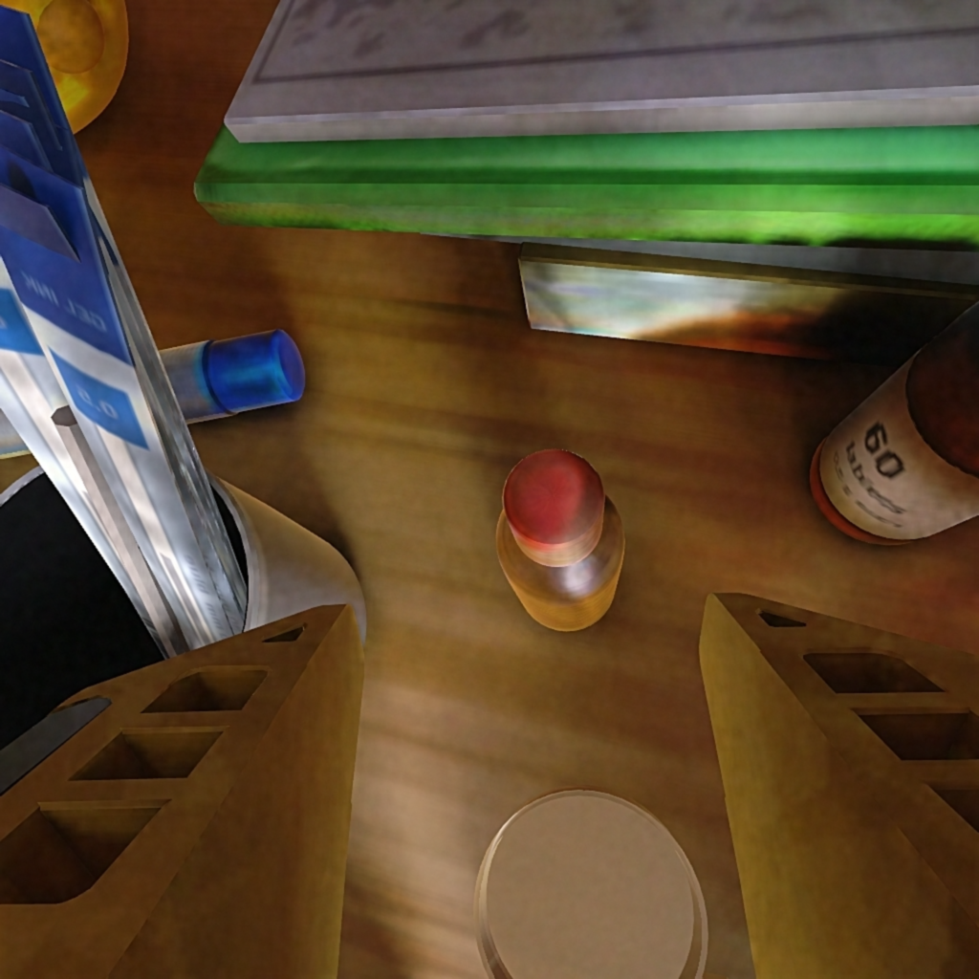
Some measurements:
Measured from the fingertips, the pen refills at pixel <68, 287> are 7.7 cm away.
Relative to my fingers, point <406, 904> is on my left.
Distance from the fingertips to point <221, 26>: 34.6 cm.
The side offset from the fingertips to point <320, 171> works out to 4.7 cm left.
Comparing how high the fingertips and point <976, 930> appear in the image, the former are higher.
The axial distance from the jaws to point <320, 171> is 9.2 cm.
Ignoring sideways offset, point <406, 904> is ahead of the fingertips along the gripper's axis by 1.6 cm.
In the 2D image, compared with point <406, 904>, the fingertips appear higher.
